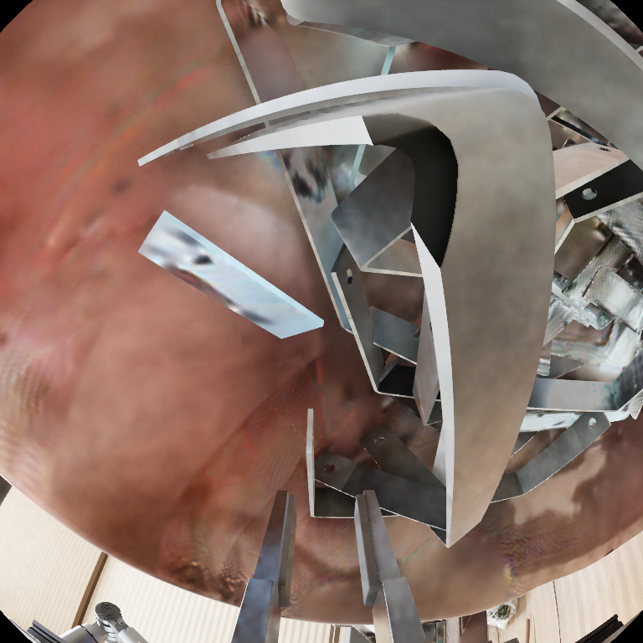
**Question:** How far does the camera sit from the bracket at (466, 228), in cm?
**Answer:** 1.6cm

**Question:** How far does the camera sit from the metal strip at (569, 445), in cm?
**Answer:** 11.7cm

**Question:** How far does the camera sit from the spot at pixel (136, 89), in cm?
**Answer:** 4.6cm

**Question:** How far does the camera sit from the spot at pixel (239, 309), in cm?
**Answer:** 8.0cm

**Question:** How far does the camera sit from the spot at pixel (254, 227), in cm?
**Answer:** 10.1cm

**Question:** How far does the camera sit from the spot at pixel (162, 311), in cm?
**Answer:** 9.4cm

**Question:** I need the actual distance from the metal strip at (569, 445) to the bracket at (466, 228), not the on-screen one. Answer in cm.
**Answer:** 18.3cm

